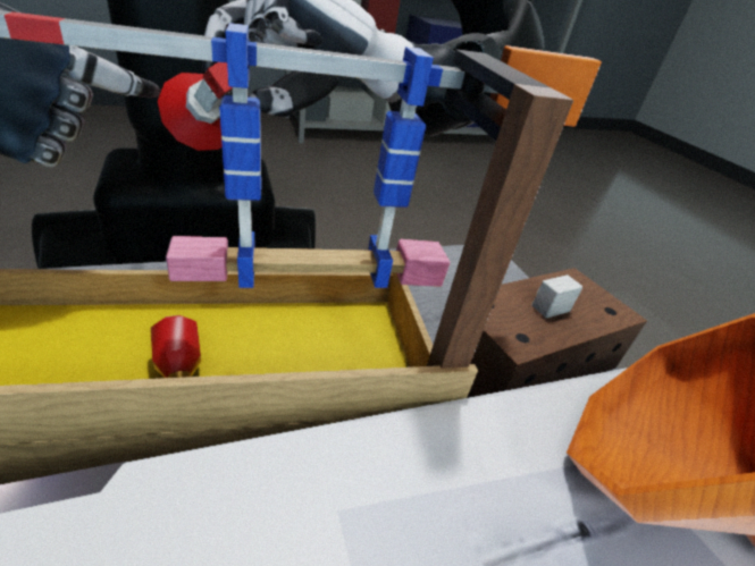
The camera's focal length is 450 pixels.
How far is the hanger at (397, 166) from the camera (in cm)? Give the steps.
Physical size ≈ 12.6 cm
Edges: (377, 287), (417, 48)
Size in the image = √((417 − 377)² + (287 − 48)²) = 242 px
Depth = focal length × physical size ÷ size in the image = 450 × 12.6 ÷ 242 = 23.4 cm
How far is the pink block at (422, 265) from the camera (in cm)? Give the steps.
Physical size ≈ 2.9 cm
Edges: (422, 285), (424, 240)
Size in the image = √((424 − 422)² + (285 − 240)²) = 45 px
Depth = focal length × physical size ÷ size in the image = 450 × 2.9 ÷ 45 = 29.0 cm
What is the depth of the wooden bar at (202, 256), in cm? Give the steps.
Physical size ≈ 2.5 cm
Edges: (202, 237), (202, 281)
Size in the image = 281 − 237 = 44 px
Depth = focal length × physical size ÷ size in the image = 450 × 2.5 ÷ 44 = 25.6 cm
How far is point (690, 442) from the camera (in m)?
0.228
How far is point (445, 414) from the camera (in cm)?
23.8
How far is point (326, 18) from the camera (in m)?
0.347
